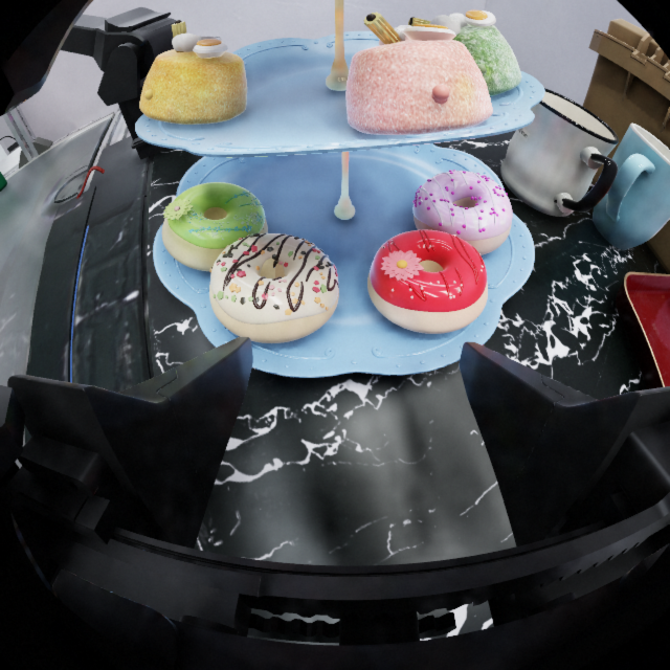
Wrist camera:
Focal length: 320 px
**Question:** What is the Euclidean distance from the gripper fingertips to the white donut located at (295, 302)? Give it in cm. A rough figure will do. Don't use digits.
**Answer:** four centimetres

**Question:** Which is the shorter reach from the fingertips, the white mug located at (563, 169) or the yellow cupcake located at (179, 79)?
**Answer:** the yellow cupcake

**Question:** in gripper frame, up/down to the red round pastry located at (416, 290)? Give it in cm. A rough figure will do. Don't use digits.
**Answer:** one centimetre up

